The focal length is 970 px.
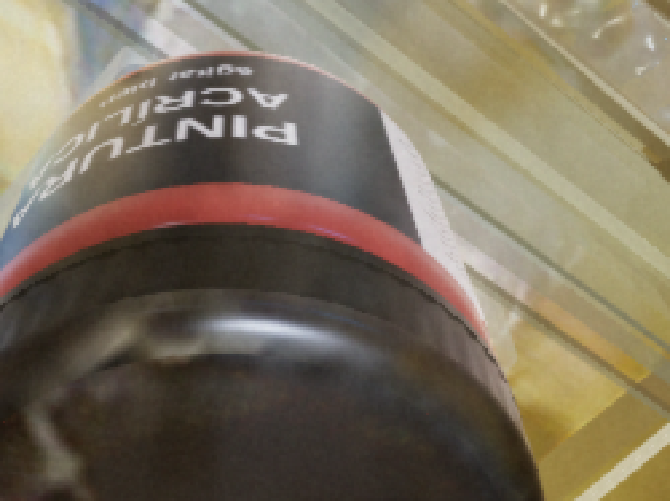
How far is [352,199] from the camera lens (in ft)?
0.358

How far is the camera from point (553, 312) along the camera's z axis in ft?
1.195

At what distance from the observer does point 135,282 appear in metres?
0.089

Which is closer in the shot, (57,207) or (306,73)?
(57,207)

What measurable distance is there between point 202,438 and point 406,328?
0.022m

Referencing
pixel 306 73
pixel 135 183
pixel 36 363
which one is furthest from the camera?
pixel 306 73

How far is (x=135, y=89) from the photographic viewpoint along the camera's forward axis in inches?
5.28

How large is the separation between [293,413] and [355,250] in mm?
18

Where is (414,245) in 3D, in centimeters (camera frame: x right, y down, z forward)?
(0.9, -0.1, 11.0)

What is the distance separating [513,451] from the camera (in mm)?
96

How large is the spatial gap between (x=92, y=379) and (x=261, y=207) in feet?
0.087

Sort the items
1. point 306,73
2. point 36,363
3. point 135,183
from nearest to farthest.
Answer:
point 36,363, point 135,183, point 306,73

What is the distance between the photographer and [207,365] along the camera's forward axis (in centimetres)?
8.6

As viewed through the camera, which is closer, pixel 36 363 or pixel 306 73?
pixel 36 363

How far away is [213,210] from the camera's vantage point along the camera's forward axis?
0.101 meters

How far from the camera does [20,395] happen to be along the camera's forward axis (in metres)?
0.087

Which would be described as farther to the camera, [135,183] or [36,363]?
[135,183]

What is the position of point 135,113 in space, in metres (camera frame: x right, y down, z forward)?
(-0.026, -0.018, 0.126)

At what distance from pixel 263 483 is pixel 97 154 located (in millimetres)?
48

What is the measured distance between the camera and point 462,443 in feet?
0.306

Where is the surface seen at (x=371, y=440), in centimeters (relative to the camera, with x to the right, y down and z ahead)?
(0.3, 1.8, 9.2)

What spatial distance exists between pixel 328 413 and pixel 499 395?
0.061 feet
